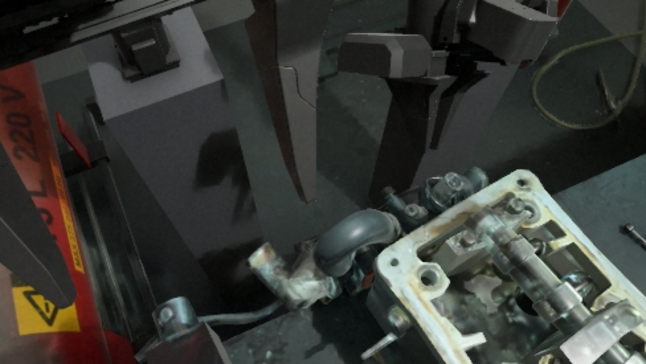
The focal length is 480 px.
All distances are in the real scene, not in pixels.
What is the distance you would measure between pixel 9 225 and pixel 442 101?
359mm

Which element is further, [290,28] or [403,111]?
[403,111]

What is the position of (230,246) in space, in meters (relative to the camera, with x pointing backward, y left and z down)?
(-0.955, 0.186, 0.131)

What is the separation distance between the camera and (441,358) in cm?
30.8

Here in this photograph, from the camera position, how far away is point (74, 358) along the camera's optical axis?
2.541 ft

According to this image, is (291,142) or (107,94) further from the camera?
(107,94)

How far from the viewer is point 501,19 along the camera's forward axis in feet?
1.115

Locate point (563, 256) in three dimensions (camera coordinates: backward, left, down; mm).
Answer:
(-355, -172, 53)

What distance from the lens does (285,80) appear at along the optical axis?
15.3 cm

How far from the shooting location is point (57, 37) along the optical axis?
0.140 metres

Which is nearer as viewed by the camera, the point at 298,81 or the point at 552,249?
the point at 298,81

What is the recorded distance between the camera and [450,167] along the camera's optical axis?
1126mm

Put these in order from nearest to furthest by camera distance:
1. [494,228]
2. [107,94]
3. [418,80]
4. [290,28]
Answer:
[290,28] < [494,228] < [418,80] < [107,94]

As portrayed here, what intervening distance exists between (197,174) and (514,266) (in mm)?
489

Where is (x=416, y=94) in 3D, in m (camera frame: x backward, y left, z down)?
(-0.407, -0.078, -0.073)

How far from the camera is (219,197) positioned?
0.766 metres

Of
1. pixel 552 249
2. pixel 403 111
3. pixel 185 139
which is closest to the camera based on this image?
pixel 552 249

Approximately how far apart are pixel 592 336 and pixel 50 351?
0.780 meters

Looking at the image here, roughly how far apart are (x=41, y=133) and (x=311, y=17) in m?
1.099

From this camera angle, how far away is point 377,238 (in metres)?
0.330

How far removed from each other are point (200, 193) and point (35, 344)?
14.29 inches

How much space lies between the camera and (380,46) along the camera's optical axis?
33.3cm

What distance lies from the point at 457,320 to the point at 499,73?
1.957 ft
